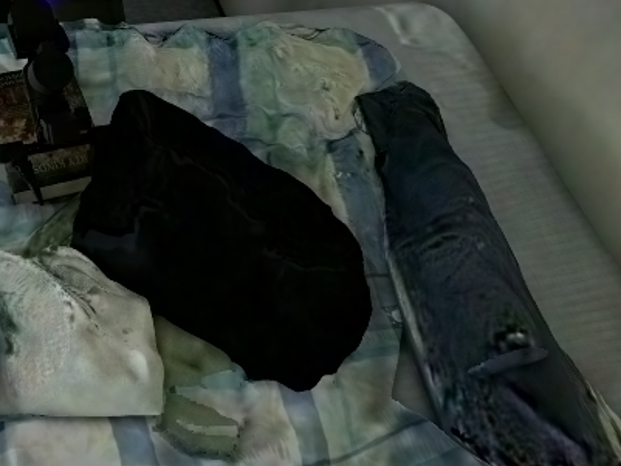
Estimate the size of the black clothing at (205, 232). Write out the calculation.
Real size ≈ 48.0 cm
Opposite edges: (97, 159), (362, 339)
Size in the image = √((362 − 97)² + (339 − 159)²) = 320 px
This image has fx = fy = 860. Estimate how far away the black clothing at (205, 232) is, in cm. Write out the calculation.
Distance = focal length × real size ÷ size in the image = 860 × 48.0 ÷ 320 = 129.0 cm
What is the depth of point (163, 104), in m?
1.324
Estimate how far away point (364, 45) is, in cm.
161.1
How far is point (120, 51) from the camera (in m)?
1.530
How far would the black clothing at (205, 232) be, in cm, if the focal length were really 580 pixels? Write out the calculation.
Distance = focal length × real size ÷ size in the image = 580 × 48.0 ÷ 320 = 87.0 cm
